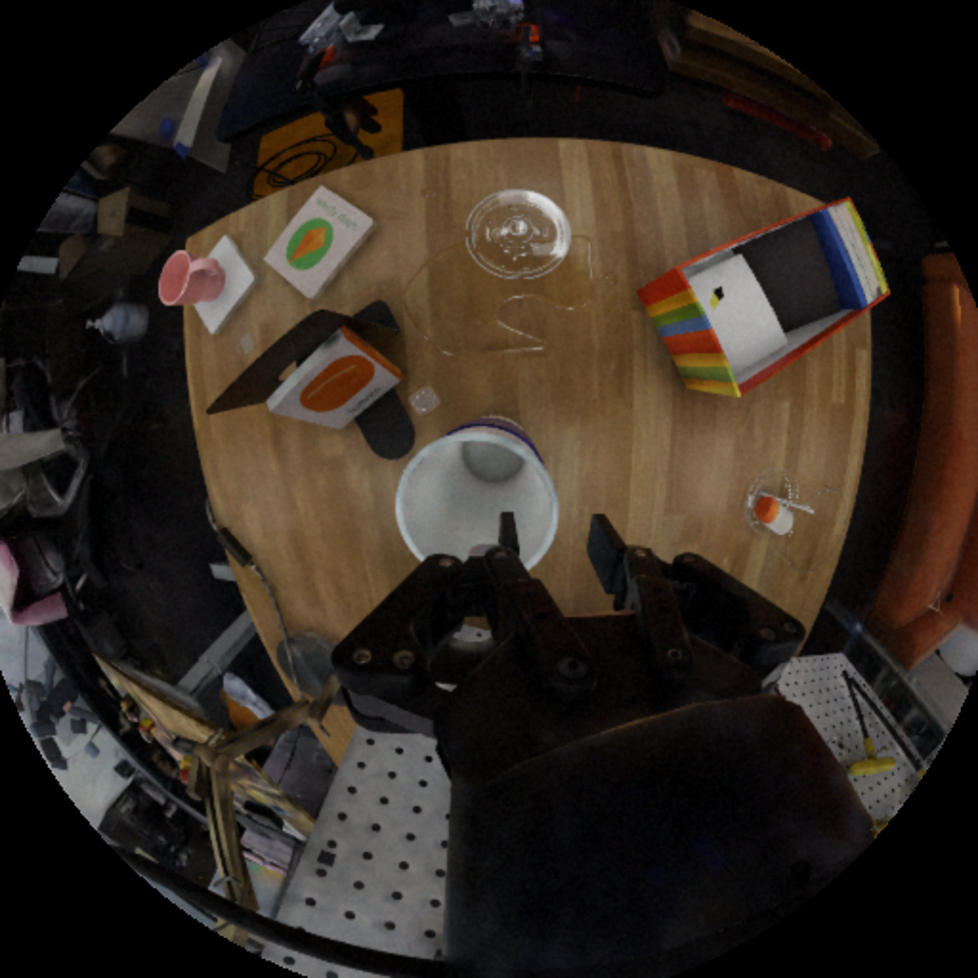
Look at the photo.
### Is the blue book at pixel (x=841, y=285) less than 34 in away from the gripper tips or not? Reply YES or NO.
YES

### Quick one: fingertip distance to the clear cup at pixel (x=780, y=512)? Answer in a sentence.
From the end effector fingertips to the clear cup at pixel (x=780, y=512) it is 10.6 in.

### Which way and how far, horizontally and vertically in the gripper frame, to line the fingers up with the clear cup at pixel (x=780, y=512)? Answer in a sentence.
To line the gripper up with the clear cup at pixel (x=780, y=512) in its own frame, it should move 9.9 in to the right and 1.4 in down.

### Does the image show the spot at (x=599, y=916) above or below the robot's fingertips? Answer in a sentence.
The spot at (x=599, y=916) appears below the robot's fingertips in the image.

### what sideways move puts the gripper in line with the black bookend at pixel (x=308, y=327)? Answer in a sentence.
Centering the tool tip on the black bookend at pixel (x=308, y=327) calls for a sideways translation of 5.4 in to the left.

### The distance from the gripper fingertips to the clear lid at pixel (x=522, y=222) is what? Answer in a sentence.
The gap from the gripper tips to the clear lid at pixel (x=522, y=222) is around 10.2 in.

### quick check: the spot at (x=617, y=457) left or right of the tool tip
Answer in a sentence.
For alignment with the spot at (x=617, y=457), the direction of travel is right.

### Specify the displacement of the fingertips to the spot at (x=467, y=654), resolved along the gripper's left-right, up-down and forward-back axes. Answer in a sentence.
Expressed in the hand's own frame, the displacement to the spot at (x=467, y=654) is 1.9 in to the left, 5.9 in down and 2.5 in forward.

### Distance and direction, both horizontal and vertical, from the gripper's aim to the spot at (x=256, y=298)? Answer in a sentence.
Lining the jaws up with the spot at (x=256, y=298) requires a translation of 11.4 in to the left and 6.8 in up.

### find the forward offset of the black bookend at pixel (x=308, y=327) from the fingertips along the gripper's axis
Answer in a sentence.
In the gripper's forward direction, the gap from the tips to the black bookend at pixel (x=308, y=327) measures 2.0 in.

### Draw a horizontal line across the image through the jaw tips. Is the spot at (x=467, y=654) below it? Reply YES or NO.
YES.

